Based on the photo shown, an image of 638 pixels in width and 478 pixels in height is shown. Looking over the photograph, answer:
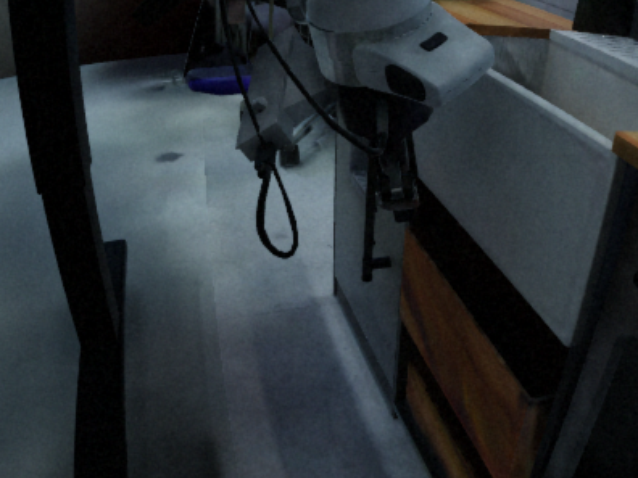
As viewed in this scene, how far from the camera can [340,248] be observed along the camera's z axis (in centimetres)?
107.4

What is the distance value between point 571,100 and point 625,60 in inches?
3.79

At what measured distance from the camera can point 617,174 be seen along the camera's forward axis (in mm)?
333

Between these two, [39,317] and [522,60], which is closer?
[522,60]

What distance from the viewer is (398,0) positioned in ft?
1.236

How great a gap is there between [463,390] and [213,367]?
524 mm

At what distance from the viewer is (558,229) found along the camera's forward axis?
397 millimetres

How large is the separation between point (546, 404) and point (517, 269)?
0.116 m

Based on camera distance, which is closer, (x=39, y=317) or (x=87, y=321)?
(x=87, y=321)

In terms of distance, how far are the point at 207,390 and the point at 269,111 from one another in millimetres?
637

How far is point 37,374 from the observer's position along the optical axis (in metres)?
0.987

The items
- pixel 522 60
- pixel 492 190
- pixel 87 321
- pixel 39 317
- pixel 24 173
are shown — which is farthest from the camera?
pixel 24 173

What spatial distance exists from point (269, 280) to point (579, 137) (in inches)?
35.78

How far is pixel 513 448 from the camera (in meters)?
0.491

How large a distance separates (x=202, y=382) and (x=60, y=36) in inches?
22.40

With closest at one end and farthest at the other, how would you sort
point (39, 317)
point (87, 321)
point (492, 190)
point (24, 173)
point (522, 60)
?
point (492, 190) < point (522, 60) < point (87, 321) < point (39, 317) < point (24, 173)

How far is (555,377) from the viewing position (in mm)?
655

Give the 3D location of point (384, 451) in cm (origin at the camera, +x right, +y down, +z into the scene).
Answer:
(8.8, 30.1, 83.3)

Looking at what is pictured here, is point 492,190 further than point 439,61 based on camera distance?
Yes

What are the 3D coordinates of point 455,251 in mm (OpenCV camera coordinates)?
(166, 15, 739)

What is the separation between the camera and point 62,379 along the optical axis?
977 millimetres

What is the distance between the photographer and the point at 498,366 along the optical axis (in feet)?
1.653

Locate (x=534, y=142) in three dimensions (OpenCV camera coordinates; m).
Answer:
(0.150, -0.071, 0.416)
